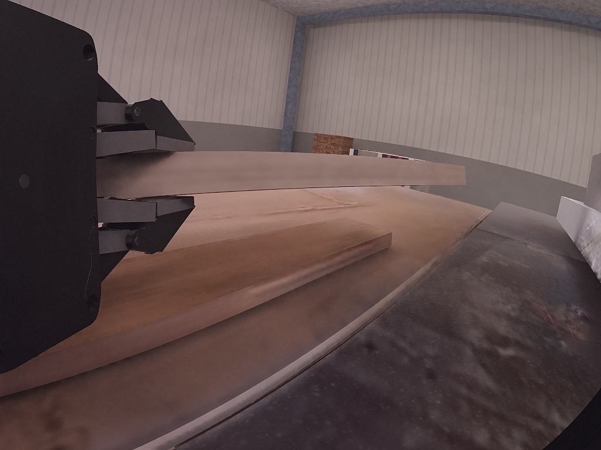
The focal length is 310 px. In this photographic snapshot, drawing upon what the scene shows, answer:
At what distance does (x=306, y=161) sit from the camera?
0.181 meters

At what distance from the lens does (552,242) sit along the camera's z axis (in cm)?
59.9

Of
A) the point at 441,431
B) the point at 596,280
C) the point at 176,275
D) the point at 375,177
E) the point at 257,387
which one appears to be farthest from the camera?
the point at 596,280

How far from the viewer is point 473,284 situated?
1.075 feet

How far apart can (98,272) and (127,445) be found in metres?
0.102

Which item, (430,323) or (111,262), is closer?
(111,262)

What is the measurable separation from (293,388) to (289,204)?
49.1cm

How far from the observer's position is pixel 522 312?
0.868ft

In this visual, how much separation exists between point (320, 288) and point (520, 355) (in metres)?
0.197

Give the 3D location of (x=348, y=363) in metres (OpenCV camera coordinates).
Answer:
(0.031, 0.090, 0.187)

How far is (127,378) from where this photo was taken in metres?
0.150

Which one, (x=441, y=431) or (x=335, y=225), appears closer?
(x=441, y=431)

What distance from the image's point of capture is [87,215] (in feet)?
0.227

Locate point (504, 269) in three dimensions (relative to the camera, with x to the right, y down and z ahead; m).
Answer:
(0.297, 0.065, 0.385)

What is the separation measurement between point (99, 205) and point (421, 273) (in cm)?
38.8

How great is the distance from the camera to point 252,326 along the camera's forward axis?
227 millimetres

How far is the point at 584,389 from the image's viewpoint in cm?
14.3
